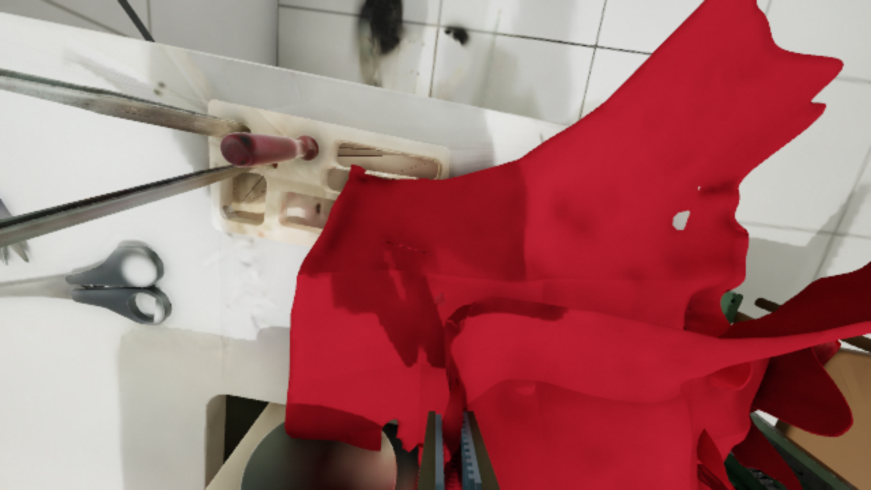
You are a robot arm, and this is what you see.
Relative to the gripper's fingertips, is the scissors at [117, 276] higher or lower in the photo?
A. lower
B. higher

B

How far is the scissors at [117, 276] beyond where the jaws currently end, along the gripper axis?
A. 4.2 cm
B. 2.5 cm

A

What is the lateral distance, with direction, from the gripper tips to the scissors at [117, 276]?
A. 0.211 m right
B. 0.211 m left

B

